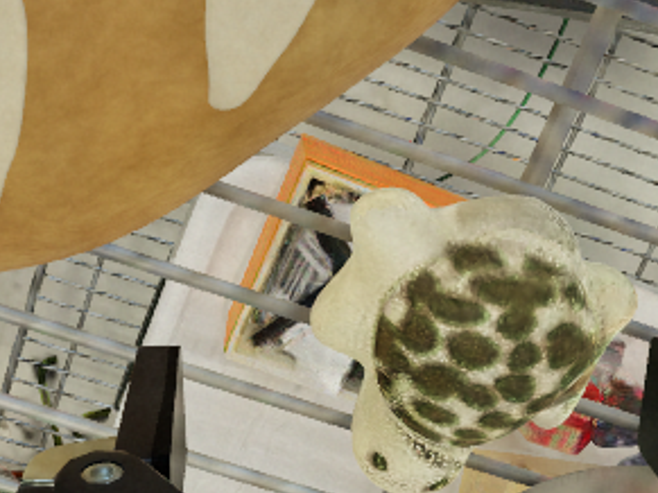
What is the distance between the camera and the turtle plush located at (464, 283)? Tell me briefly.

0.173 meters.

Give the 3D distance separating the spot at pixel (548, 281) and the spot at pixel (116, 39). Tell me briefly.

The distance is about 0.087 meters.

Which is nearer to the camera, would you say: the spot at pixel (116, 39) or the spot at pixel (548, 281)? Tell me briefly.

Pretty sure it's the spot at pixel (116, 39).

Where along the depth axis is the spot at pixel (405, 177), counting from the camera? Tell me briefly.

Around 0.623 meters.

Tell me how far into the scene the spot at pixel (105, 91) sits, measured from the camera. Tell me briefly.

Its depth is about 0.138 meters.

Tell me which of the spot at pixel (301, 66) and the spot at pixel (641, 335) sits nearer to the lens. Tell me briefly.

The spot at pixel (301, 66), by the look of it.

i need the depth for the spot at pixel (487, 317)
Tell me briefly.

0.174 meters, roughly.

